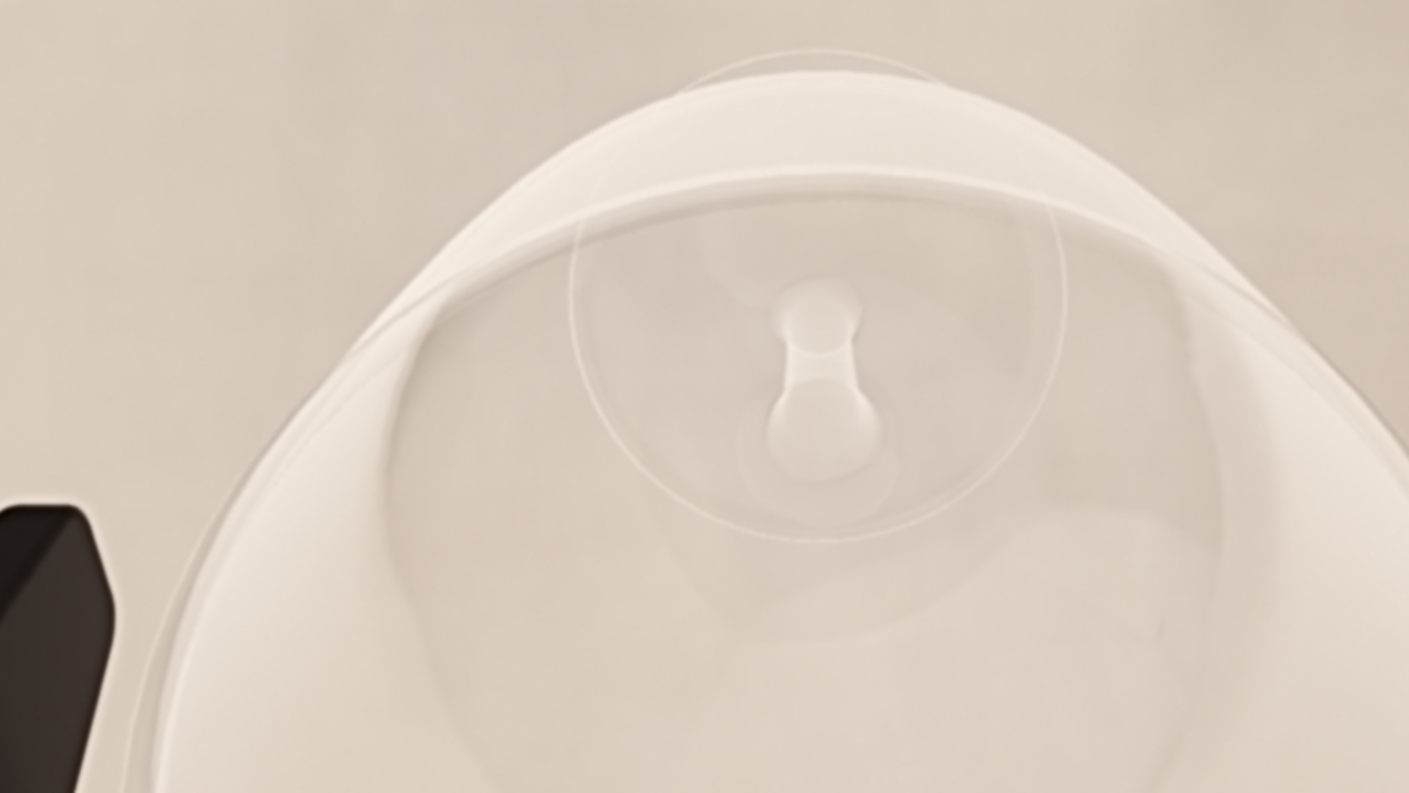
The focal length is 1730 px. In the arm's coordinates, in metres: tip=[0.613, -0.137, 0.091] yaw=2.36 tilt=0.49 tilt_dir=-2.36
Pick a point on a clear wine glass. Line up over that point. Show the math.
Clear wine glass: pixel (879, 658)
Spot straight below the gripper: (829, 459)
Gap right in the image: about 0.003 m
Gap up in the image: about -0.014 m
Image right, in the arm's axes = (cos(yaw), sin(yaw)) = (cos(2.36), sin(2.36)) = (-0.710, 0.704)
Image up, in the arm's axes = (-sin(yaw), cos(yaw)) = (-0.704, -0.710)
Move = gap right * image right + gap up * image up = 0.003 * (-0.710, 0.704) + (-0.014) * (-0.704, -0.710) = (0.008, 0.012) m
New position = tip + move = (0.613, -0.137) + (0.008, 0.012) = (0.621, -0.125) m
Distance to move = sqrt(0.008^2 + 0.012^2) = 0.014 m
Lined up to begin with (within 0.02 m)? 0.014 < 0.02, so yes
